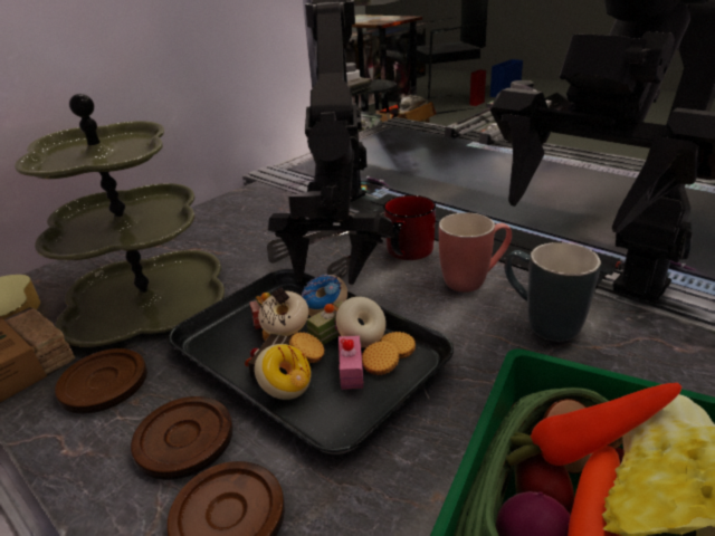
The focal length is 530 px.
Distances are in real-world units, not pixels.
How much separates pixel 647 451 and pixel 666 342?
1.081ft

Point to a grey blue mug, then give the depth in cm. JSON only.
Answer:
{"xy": [572, 279], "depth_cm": 64.6}

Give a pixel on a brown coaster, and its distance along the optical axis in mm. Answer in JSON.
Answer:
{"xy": [101, 383], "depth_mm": 687}

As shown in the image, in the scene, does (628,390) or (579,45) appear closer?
(579,45)

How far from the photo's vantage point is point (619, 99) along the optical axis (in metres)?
0.427

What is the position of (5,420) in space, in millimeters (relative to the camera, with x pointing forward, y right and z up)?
(649, -430, -186)

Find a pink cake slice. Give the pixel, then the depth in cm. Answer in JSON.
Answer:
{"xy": [353, 366], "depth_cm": 64.1}

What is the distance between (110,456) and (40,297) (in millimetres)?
424

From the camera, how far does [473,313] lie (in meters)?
0.778

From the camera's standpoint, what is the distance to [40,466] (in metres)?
0.585

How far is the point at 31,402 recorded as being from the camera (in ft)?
2.209

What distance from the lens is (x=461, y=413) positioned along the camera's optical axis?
24.14 inches

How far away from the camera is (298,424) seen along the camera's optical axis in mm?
609

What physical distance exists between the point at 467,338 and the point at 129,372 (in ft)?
1.485

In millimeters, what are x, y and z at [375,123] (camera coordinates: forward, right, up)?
(1726, 60, 469)

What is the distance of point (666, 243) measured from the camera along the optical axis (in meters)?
0.704

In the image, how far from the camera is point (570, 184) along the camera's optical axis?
114.6 centimetres

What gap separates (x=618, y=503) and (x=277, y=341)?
0.441m

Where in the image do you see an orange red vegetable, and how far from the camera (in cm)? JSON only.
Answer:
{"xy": [570, 429], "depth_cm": 47.1}

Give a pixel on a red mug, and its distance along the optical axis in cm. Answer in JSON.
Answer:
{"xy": [418, 217], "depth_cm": 87.2}

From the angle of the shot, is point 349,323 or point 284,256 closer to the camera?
point 349,323

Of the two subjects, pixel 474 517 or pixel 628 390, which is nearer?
pixel 474 517
